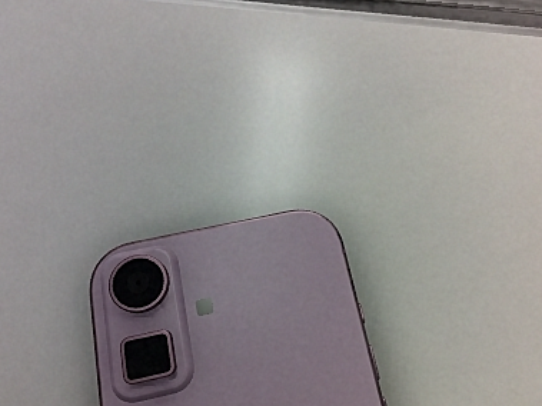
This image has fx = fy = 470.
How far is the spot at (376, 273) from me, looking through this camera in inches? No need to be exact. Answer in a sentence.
It's about 6 inches away.

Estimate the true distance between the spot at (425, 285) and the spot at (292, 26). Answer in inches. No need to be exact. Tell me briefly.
About 4 inches apart.

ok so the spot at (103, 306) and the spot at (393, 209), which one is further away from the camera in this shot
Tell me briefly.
Looks like the spot at (393, 209).

